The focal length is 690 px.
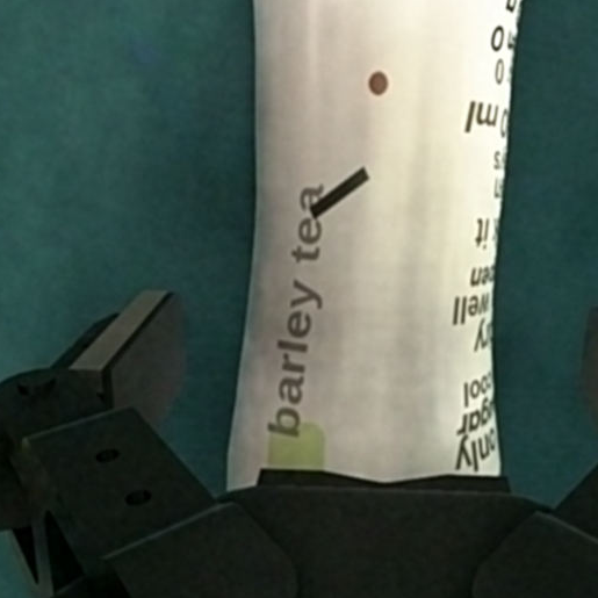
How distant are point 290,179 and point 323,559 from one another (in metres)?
0.074

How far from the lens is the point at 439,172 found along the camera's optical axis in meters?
0.123

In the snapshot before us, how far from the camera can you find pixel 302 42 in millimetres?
123

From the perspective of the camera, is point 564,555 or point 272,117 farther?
point 272,117

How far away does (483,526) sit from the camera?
0.252ft

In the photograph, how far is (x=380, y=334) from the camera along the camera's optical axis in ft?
0.424

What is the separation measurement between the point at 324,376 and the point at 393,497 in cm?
5.1

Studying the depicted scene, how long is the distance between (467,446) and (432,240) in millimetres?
42

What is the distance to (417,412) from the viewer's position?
132 mm

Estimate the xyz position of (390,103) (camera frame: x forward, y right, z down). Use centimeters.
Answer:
(12.0, 1.7, -3.5)

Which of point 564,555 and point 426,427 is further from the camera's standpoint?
point 426,427

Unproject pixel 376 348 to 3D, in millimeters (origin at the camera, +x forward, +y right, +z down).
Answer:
(130, 15, 9)

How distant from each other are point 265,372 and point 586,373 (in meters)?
0.066

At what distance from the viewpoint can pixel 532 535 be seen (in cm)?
6.3

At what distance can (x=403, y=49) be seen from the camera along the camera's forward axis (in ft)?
0.387

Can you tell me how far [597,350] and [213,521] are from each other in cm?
9.4

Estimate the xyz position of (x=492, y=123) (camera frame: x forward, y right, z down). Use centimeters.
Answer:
(12.5, 3.7, -3.4)

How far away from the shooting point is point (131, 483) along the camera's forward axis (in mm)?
77

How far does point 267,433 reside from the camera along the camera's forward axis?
139mm
